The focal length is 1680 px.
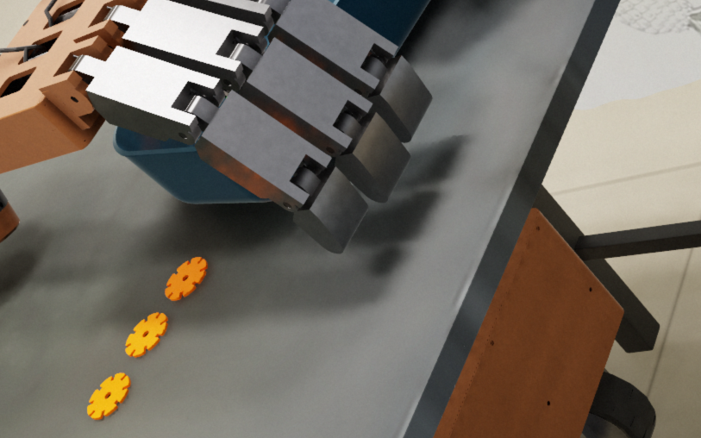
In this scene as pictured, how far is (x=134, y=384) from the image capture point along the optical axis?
0.969m

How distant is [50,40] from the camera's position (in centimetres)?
99.7

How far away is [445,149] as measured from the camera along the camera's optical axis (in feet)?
3.042

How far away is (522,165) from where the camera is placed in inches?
34.26

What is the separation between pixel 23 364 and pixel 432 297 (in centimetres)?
34.5

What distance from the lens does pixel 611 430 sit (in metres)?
1.679

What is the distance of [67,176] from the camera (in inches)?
48.37

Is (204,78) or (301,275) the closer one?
(204,78)

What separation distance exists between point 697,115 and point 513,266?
623 millimetres

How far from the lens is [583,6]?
3.071ft

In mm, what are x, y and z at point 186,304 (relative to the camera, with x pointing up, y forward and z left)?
(-51, 993, 97)

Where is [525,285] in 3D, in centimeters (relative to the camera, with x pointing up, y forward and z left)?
(-6.2, 154.6, -16.1)

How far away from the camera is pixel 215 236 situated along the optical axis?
1.026 m

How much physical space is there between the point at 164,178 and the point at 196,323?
0.109 meters

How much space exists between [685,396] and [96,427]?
37.37 inches

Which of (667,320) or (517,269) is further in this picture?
(667,320)

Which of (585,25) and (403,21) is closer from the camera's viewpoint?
(585,25)

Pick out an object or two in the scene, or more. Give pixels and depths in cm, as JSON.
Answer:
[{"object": "orange snowflake block", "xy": [185, 285], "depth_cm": 100.3}]
